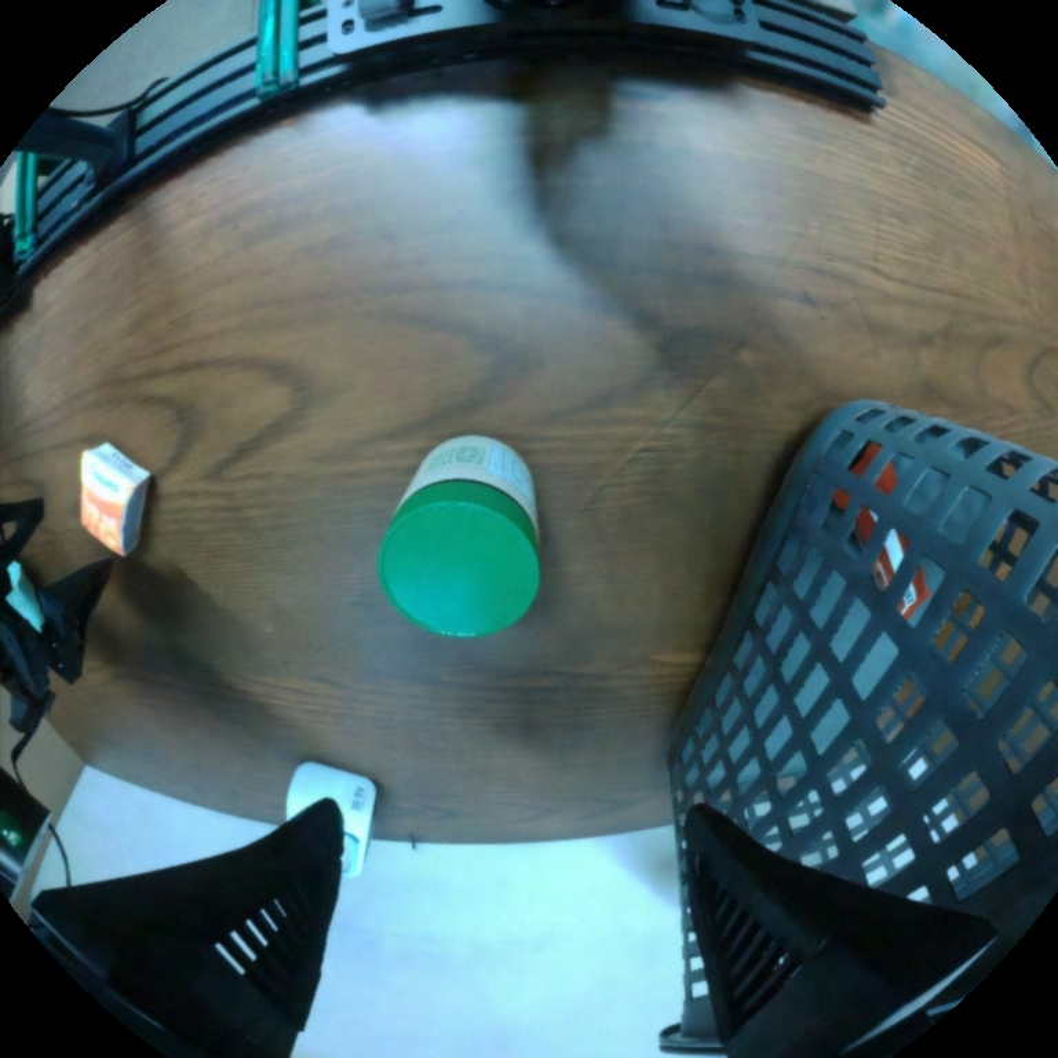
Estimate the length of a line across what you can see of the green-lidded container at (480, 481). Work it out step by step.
Actual size ≈ 5.5 cm
Edges: (419, 468), (534, 493)
Size in the image = sqrt((534 - 419)^2 + (493 - 468)^2) = 118 px
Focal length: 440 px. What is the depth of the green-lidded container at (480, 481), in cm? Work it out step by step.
Distance = focal length * actual size / size in the image = 440 * 5.5 / 118 = 20.5 cm
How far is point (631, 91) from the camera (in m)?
0.14
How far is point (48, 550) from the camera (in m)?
0.26
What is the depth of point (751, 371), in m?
0.21
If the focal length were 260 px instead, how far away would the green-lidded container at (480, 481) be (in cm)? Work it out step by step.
Distance = focal length * actual size / size in the image = 260 * 5.5 / 118 = 12.1 cm
